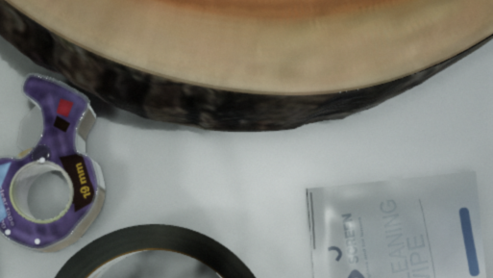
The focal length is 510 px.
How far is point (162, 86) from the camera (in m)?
0.202
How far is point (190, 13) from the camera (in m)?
0.190
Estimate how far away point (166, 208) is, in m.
0.256
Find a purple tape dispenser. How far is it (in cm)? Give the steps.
Location: (41, 144)
Endpoints: (19, 246), (83, 93)
Span in pixels = √((83 - 19)² + (246 - 93)²) = 166 px
True span ≈ 7.5 cm
Depth = focal length × true span / span in pixels = 510 × 7.5 / 166 = 23.0 cm
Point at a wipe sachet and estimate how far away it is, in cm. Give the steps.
Location: (431, 263)
Endpoints: (312, 256), (482, 238)
Span in pixels = √((482 - 312)² + (256 - 238)²) = 171 px
True span ≈ 8.5 cm
Depth = focal length × true span / span in pixels = 510 × 8.5 / 171 = 25.4 cm
